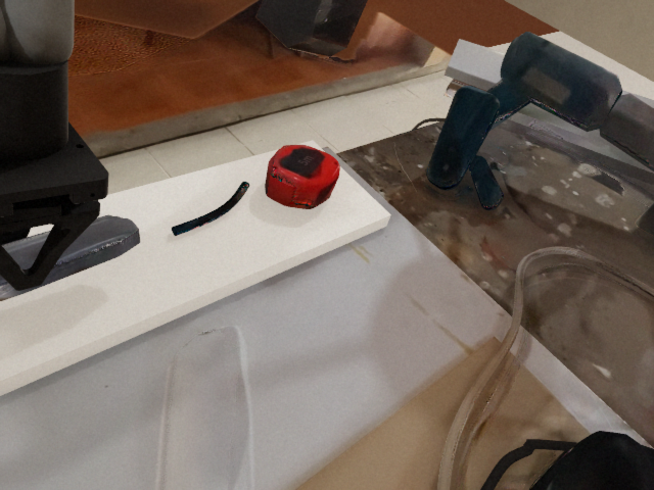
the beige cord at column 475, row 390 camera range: 0.349 metres
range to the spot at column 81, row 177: 0.235 metres
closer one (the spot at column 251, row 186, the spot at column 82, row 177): the spot at column 82, row 177
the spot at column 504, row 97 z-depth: 0.620 metres
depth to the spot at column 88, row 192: 0.239 metres
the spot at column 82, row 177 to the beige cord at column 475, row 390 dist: 0.297 metres
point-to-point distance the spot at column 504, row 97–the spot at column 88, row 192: 0.549 metres
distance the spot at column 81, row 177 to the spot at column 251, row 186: 0.238 metres
